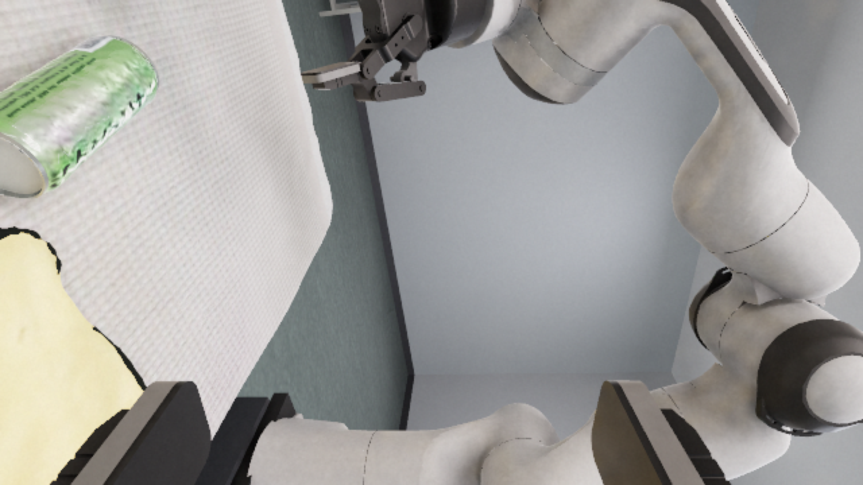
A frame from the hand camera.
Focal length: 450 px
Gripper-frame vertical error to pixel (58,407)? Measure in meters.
down by 0.171m
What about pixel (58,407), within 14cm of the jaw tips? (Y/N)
N
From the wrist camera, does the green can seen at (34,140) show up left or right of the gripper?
left
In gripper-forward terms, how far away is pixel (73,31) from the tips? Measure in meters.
0.311m
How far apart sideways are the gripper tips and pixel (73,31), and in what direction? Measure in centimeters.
left by 27.5cm
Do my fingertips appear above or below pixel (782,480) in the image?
above
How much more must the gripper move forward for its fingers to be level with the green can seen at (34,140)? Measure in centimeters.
18.4cm
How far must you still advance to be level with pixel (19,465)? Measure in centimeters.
12.3cm
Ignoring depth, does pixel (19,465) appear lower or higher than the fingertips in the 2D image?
lower
